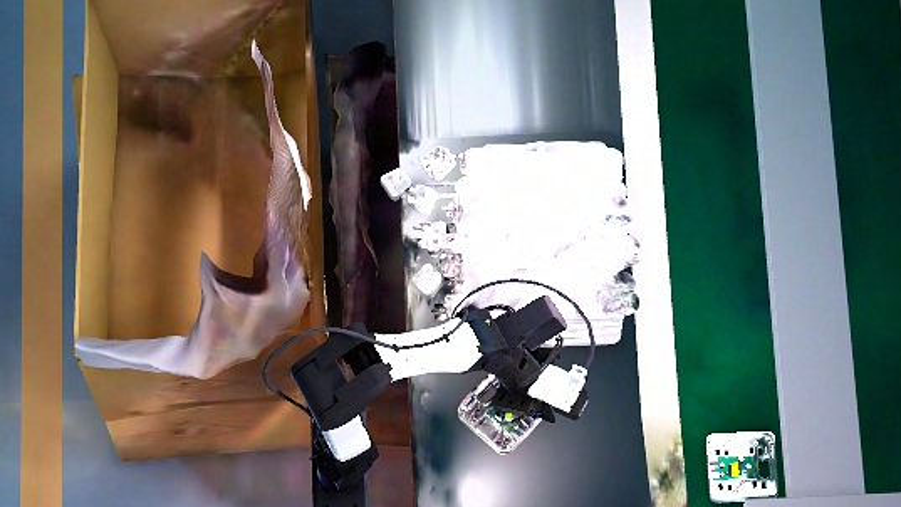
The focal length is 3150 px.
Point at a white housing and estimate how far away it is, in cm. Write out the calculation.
Position in the image: (747, 470)
Edge pixels: (708, 468), (776, 465)
Span in pixels = sqrt((776 - 708)^2 + (468 - 465)^2) = 68 px
Real span: about 10.1 cm
Distance = focal length * real span / span in pixels = 3150 * 10.1 / 68 = 467.9 cm
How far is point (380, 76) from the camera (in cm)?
511.4
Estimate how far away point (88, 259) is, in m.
4.812
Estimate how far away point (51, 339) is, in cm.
534.8
